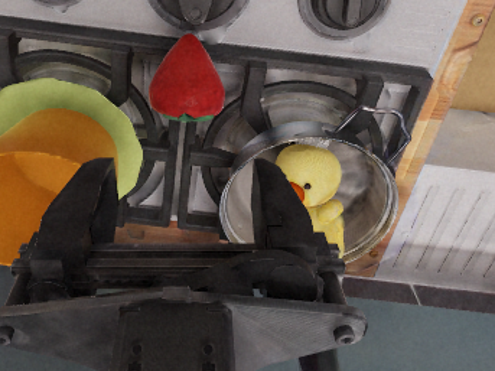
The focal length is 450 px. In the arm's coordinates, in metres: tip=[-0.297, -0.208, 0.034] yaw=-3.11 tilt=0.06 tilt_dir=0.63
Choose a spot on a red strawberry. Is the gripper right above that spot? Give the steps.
Red strawberry: at (198, 80)
Spot straight below the gripper: (192, 110)
Gap right in the image ~ 0.002 m
Gap up in the image ~ 0.014 m
Image right, in the arm's axes = (cos(yaw), sin(yaw)) = (cos(-3.11), sin(-3.11)) = (-1.000, -0.032)
Image up, in the arm's axes = (-sin(yaw), cos(yaw)) = (0.032, -1.000)
Move = gap right * image right + gap up * image up = 0.002 * (-1.000, -0.032) + 0.014 * (0.032, -1.000) = (-0.002, -0.014) m
Target = tip + move = (-0.297, -0.208) + (-0.002, -0.014) = (-0.299, -0.222) m
Distance to move = sqrt((-0.002)**2 + (-0.014)**2) = 0.014 m
Lined up (within 0.02 m)? 0.014 < 0.02, so yes
